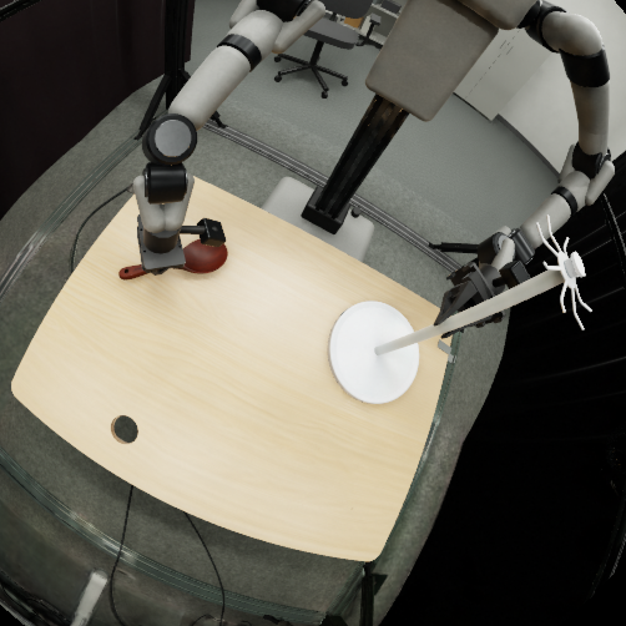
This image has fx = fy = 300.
Measure the white hook stand near (x=374, y=358) to the spot at (x=429, y=435), straight line. Report lengths in m. Return JSON. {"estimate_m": 0.936}
Guess how far the white hook stand near (x=374, y=358) is from the lens. Report lengths in m. Return JSON. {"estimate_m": 0.574}
the spot at (x=70, y=201) or the spot at (x=288, y=168) nearer to camera
Return JSON. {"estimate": "spot at (x=70, y=201)"}
depth from camera for the spot at (x=154, y=323)
Report lengths in m. Return JSON. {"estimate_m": 0.470}
What's the distance from my viewpoint to the spot at (x=210, y=260), in m? Return JSON. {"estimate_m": 0.527}
Tell me the distance from the viewpoint to the spot at (x=429, y=435). Report lengths in m. Return JSON. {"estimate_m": 1.247}
